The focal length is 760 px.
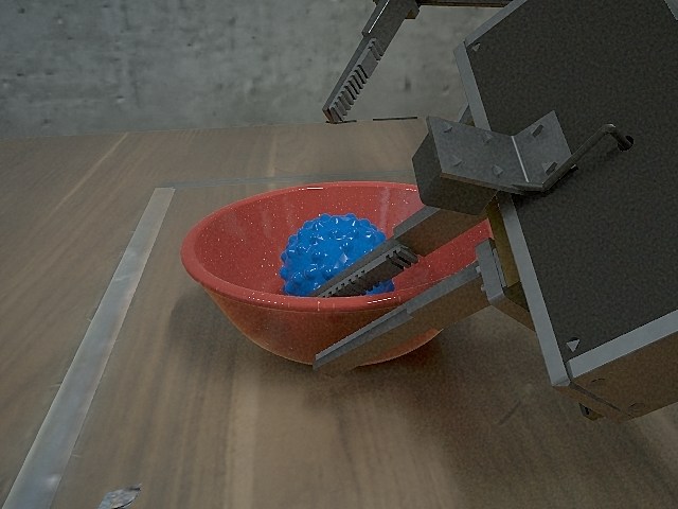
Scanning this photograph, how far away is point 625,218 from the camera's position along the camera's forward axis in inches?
9.00

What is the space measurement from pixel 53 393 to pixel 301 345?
0.397 feet

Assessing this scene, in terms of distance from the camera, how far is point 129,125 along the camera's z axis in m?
0.886

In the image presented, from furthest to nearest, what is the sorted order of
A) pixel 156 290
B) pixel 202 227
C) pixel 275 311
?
pixel 156 290
pixel 202 227
pixel 275 311

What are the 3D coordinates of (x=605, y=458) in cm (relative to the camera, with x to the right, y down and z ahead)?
(10.5, 8.0, 30.1)

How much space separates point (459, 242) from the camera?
1.377ft

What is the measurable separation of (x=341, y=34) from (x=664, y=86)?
661mm

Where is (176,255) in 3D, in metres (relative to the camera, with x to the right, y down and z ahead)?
(-0.111, 0.000, 0.519)

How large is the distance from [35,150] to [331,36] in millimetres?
346

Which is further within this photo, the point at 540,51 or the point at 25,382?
the point at 25,382

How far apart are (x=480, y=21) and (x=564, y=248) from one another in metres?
0.683

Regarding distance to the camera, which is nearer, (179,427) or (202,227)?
(179,427)

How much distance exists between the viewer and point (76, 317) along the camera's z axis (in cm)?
43.5

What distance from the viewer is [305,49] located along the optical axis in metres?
0.865

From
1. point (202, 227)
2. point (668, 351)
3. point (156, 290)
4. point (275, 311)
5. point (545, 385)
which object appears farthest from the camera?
point (156, 290)

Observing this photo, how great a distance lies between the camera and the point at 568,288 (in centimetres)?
23.3

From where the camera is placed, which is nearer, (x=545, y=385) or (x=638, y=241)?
(x=638, y=241)

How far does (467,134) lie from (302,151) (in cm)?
51.9

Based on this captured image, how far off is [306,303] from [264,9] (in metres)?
0.607

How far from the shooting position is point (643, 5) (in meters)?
0.256

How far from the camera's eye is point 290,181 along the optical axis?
67.1 cm

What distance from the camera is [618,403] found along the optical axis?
23.6 centimetres

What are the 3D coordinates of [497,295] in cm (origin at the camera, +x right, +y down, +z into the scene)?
(5.3, 1.4, 25.5)
